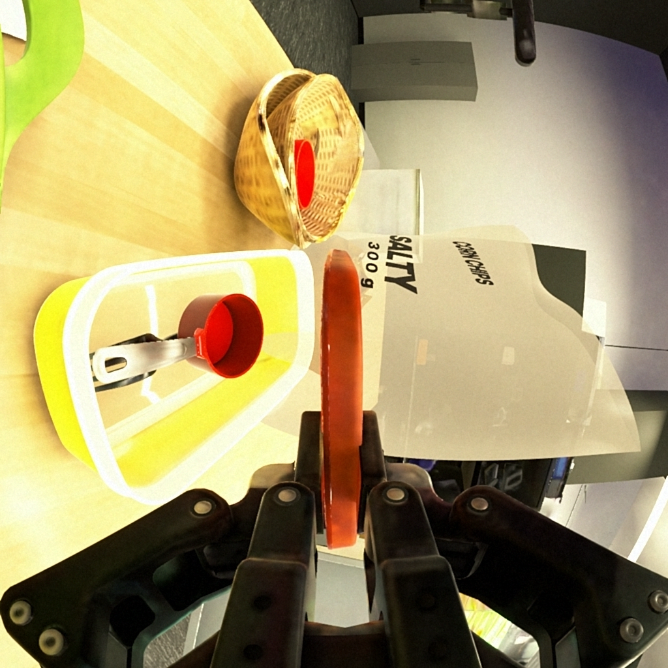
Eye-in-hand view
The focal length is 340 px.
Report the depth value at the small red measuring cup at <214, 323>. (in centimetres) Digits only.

25.3

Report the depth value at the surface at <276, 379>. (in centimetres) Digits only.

29.5

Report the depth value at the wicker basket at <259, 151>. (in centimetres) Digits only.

23.5

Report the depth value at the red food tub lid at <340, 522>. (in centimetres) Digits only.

10.0

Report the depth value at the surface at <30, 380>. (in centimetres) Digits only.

12.3

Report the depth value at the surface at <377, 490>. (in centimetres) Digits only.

7.0

